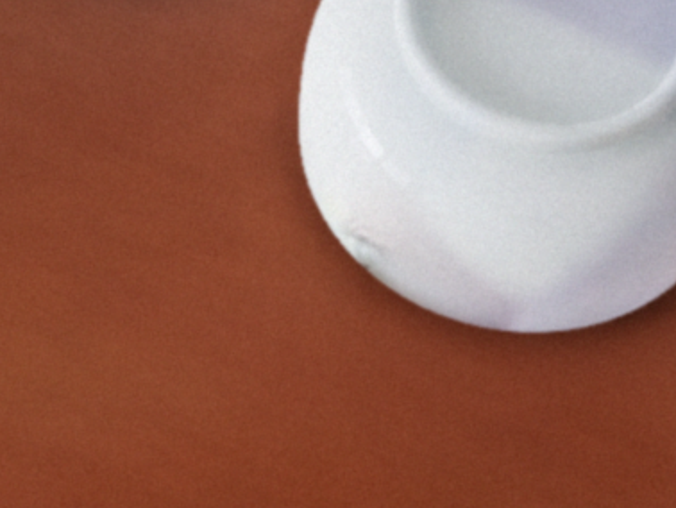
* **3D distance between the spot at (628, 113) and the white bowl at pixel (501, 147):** 1.1 in
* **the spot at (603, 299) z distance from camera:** 10.6 in
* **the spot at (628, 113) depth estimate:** 9.7 in
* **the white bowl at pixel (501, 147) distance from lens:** 9.8 in
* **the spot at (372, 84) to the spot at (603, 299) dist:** 2.9 in
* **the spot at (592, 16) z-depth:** 10.3 in
